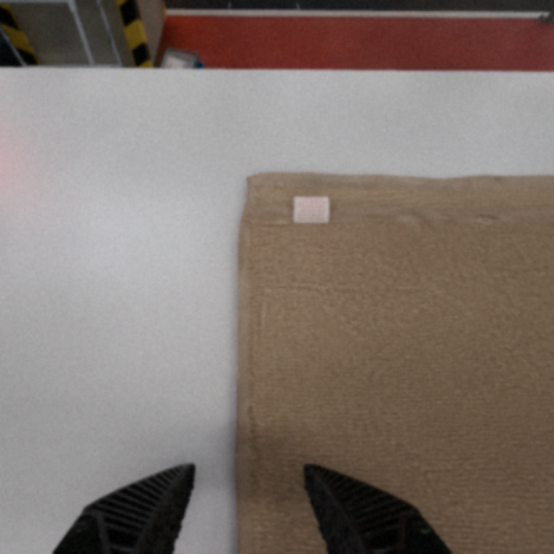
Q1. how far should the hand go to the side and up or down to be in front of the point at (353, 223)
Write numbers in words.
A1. Eighty-one millimetres to the right, then one hundred forty-three millimetres up.

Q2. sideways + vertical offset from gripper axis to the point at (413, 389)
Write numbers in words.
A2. Ninety-five millimetres to the right, then thirty-four millimetres up.

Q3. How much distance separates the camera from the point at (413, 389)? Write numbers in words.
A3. One hundred seventy-one millimetres.

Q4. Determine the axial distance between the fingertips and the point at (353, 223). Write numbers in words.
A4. Sixty-four millimetres.

